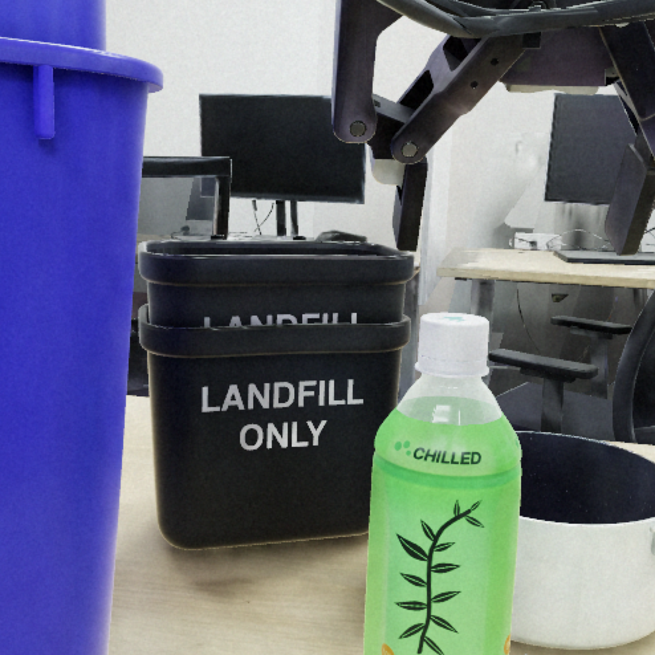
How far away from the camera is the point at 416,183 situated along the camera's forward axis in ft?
0.893

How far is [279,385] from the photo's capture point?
53.1 centimetres

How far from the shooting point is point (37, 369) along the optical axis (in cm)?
28.1

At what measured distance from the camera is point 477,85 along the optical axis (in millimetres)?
243

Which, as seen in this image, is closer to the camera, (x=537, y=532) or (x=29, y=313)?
(x=29, y=313)

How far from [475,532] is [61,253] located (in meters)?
0.195

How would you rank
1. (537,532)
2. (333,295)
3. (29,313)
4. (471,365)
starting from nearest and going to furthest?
(29,313) < (471,365) < (537,532) < (333,295)

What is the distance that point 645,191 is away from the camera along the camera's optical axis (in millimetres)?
275

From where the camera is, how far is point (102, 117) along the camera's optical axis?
0.276 meters

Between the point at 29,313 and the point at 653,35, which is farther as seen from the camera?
the point at 29,313

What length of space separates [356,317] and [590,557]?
0.687ft

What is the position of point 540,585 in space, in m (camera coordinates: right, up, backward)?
(0.120, -0.145, -0.445)

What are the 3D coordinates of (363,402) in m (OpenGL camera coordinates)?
(0.025, -0.052, -0.549)

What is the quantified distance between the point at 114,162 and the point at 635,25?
18.1cm

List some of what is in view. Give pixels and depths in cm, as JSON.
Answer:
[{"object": "green bottle", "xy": [472, 493], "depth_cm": 32.1}, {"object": "black landfill bin", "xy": [305, 463], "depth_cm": 54.9}]

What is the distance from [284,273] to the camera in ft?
1.681

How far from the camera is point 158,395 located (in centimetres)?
52.7

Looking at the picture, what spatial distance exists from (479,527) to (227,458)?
0.811ft
